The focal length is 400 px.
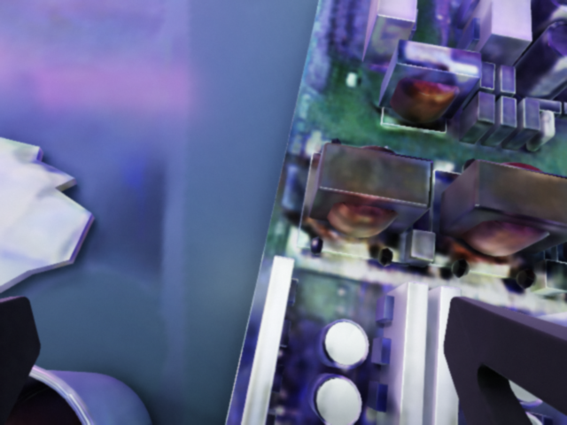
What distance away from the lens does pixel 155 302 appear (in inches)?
8.15

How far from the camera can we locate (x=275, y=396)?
0.537 ft

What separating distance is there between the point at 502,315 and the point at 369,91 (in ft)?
0.568

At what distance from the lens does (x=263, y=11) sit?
0.900 ft

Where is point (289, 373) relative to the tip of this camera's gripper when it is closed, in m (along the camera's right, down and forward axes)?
(0.012, 0.043, 0.080)

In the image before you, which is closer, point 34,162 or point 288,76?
point 34,162

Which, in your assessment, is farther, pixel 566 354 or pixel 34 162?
pixel 34 162

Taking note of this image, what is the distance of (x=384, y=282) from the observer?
0.181 m

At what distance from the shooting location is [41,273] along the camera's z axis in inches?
8.35

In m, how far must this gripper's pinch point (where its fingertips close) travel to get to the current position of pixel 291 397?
0.094

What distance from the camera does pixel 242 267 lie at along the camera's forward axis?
213 mm

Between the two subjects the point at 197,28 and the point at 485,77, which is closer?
the point at 485,77

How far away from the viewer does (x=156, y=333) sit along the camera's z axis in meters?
0.202

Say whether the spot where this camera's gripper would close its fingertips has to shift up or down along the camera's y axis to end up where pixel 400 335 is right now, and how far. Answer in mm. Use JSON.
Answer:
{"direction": "down", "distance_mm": 21}

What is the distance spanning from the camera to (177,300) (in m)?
0.207

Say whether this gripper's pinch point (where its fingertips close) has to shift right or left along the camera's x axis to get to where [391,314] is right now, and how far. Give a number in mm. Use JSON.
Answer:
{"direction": "right", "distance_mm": 53}

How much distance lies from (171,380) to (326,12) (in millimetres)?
219

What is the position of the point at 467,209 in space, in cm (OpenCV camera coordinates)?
(7.3, -0.1, 15.9)

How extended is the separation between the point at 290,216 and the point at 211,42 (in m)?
0.146

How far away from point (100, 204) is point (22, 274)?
5.2cm

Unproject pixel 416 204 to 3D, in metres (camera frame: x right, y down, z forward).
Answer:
(0.051, -0.003, 0.154)

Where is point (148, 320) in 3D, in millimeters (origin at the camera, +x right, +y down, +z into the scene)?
(-69, 55, 204)

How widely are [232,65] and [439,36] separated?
12.7cm

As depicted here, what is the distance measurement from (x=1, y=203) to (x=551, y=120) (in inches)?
11.06

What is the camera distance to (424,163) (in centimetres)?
16.0

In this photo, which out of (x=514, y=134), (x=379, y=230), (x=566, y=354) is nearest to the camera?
(x=566, y=354)

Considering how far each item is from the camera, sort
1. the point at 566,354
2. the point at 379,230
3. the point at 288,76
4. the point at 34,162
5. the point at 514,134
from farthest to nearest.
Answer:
the point at 288,76 > the point at 34,162 > the point at 514,134 > the point at 379,230 > the point at 566,354
